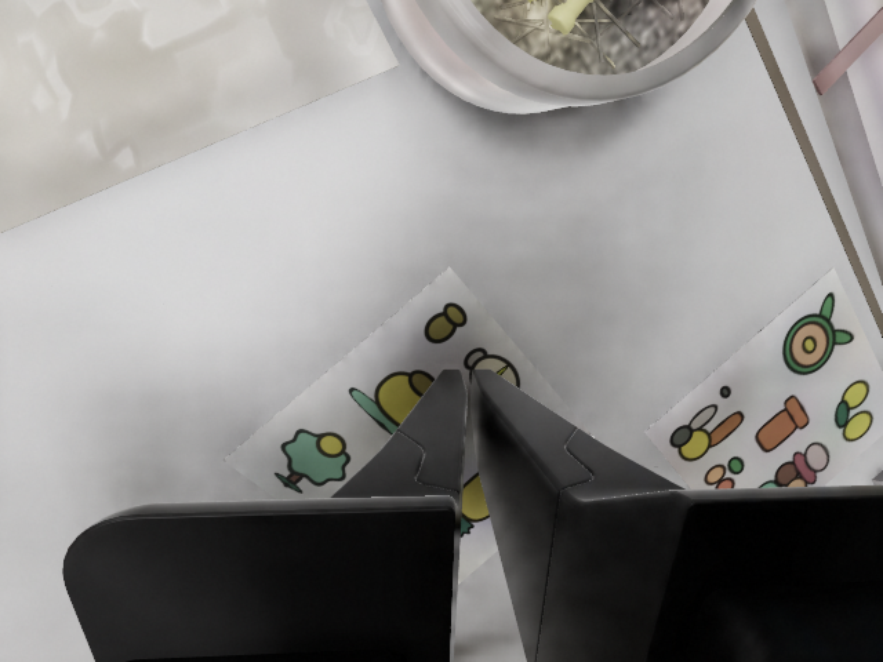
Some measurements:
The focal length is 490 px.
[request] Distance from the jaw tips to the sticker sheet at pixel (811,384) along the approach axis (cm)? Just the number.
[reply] 2.4
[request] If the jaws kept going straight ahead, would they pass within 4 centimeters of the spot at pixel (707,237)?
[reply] no
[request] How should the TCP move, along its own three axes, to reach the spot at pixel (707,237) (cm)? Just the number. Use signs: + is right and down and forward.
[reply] (6.3, -2.9, 2.3)
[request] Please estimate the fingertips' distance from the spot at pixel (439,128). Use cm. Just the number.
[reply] 5.7
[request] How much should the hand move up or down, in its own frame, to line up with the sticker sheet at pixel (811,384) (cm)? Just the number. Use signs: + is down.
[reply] 1.5
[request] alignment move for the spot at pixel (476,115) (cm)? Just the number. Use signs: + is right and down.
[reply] (0.3, -5.8)
